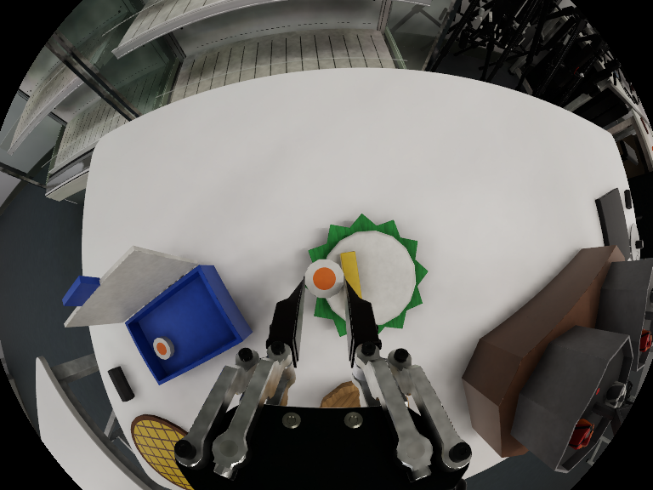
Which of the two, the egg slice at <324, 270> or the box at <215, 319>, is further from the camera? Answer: The box is deeper.
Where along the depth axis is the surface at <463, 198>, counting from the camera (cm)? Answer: 22.5 cm, roughly.
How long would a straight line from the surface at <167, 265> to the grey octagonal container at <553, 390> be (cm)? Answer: Somewhere around 32.6 cm.
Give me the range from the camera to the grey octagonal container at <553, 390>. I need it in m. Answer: About 0.104 m from the camera.
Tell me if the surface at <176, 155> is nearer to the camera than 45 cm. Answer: yes
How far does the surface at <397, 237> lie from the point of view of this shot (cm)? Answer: 19.7 cm from the camera.
